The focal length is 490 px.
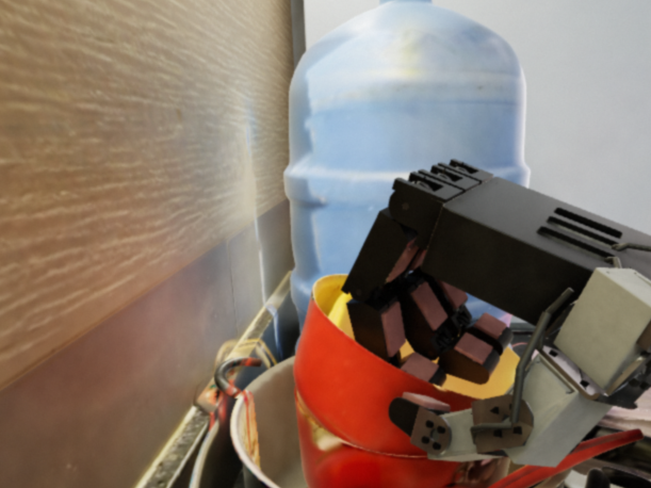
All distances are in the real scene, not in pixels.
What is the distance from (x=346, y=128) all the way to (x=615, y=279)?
1.095 ft

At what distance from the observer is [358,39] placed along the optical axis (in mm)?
483

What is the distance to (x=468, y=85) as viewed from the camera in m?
0.462

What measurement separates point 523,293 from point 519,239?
0.027 m

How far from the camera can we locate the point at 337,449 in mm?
317

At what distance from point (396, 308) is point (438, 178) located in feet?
0.276

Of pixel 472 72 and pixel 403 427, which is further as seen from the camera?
pixel 472 72

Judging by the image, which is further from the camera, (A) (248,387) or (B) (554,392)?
(A) (248,387)

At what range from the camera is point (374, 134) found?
472 millimetres

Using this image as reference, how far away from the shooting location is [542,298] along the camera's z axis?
0.231 metres

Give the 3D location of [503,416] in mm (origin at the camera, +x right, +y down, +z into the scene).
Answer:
(78, 75, 204)

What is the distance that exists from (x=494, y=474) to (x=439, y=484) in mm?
48

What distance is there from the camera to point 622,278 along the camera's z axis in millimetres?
190

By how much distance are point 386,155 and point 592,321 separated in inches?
12.02

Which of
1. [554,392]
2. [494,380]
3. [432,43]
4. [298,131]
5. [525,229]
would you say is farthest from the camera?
[298,131]

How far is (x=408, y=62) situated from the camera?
459mm

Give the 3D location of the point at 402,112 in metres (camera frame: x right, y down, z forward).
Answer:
(0.072, -0.118, 0.462)

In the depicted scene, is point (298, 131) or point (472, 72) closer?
point (472, 72)

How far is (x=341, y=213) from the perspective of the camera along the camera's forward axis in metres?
0.501

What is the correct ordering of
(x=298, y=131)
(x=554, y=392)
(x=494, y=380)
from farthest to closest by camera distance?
1. (x=298, y=131)
2. (x=494, y=380)
3. (x=554, y=392)

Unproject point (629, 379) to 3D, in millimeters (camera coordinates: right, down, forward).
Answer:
(117, 53, 180)

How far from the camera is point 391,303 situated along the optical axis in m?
0.309

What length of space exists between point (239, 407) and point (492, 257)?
241 mm
